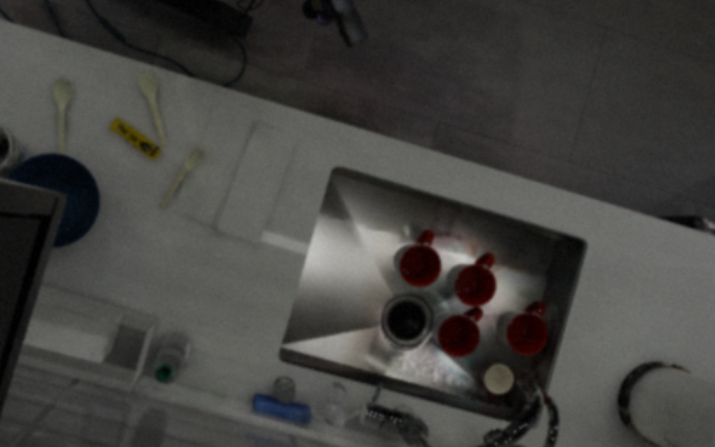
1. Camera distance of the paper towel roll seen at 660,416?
About 147 centimetres
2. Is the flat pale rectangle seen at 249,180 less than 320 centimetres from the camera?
Yes
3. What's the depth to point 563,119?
About 252 centimetres
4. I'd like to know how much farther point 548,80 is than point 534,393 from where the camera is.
About 124 centimetres
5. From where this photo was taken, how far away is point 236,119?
About 150 centimetres
